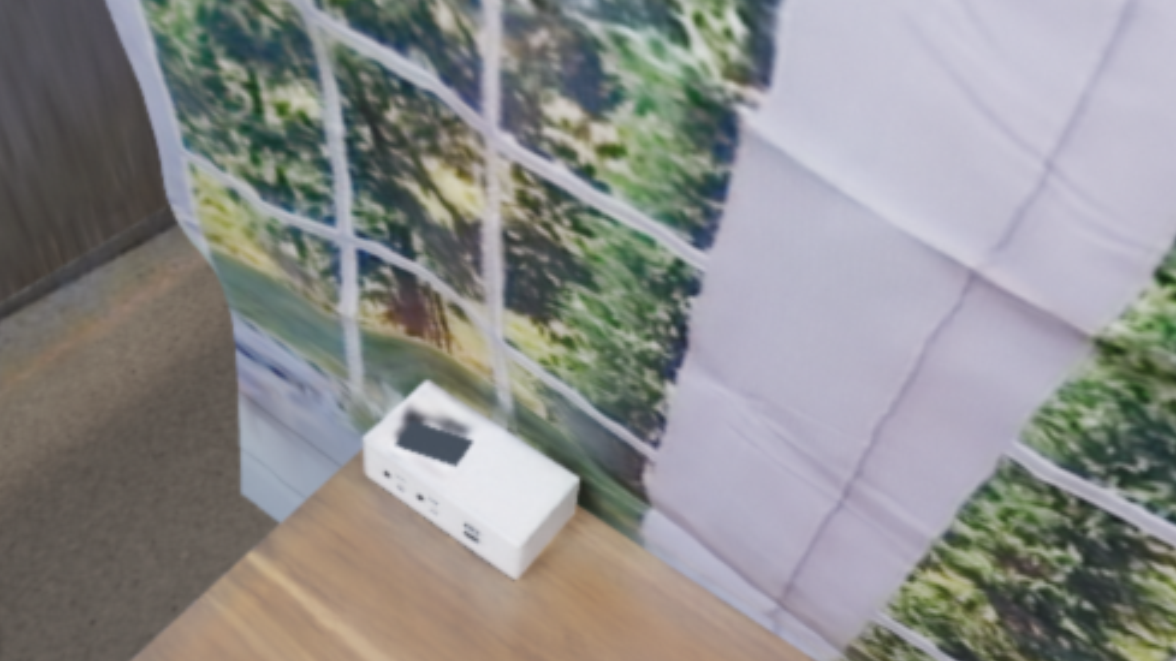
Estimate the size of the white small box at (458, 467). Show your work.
Actual size ≈ 14.5 cm
Edges: (385, 416), (554, 535)
Size in the image = √((554 − 385)² + (535 − 416)²) = 207 px
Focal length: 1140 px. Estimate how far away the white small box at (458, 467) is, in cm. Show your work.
Depth = focal length × actual size ÷ size in the image = 1140 × 14.5 ÷ 207 = 79.9 cm
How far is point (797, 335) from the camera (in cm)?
52.5
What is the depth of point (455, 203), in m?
0.65
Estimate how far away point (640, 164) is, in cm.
51.6
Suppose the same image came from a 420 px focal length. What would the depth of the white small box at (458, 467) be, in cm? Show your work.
Depth = focal length × actual size ÷ size in the image = 420 × 14.5 ÷ 207 = 29.4 cm
